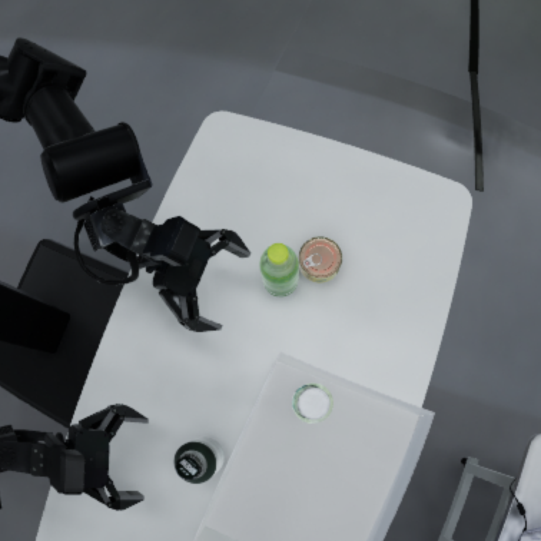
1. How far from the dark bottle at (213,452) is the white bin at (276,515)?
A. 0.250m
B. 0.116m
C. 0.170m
C
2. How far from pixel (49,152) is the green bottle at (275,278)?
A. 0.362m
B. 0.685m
A
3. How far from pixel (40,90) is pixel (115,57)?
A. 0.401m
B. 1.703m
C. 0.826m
B
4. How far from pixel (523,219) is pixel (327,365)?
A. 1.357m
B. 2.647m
A
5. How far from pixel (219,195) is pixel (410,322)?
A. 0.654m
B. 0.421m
B
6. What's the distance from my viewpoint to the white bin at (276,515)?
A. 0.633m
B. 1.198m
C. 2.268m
A
